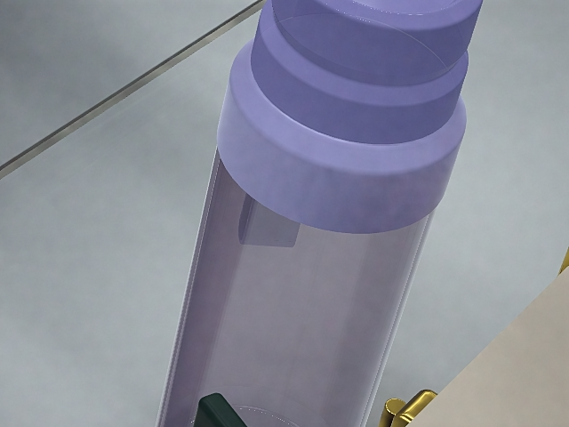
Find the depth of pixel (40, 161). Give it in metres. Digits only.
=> 0.702
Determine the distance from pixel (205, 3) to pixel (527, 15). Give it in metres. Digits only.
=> 0.136
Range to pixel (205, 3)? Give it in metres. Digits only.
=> 0.792
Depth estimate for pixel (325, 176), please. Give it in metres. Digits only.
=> 0.499
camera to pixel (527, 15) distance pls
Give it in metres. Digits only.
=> 0.830
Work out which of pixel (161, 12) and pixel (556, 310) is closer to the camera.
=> pixel (556, 310)
